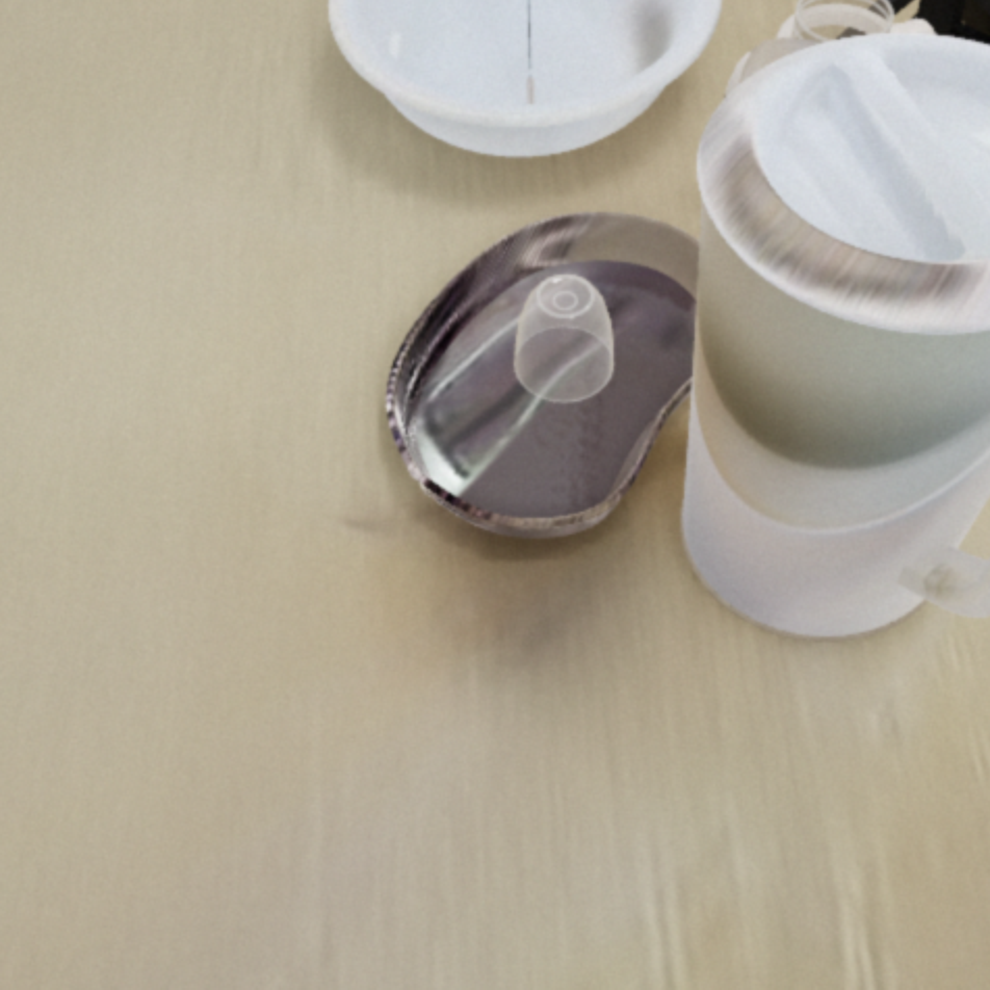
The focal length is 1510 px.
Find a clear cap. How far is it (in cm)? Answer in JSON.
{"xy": [564, 333], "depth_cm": 66.6}
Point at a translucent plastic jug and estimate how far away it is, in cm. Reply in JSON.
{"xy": [791, 541], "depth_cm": 55.8}
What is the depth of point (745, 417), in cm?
51.9
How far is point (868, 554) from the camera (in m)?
0.552
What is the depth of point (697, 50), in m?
0.744
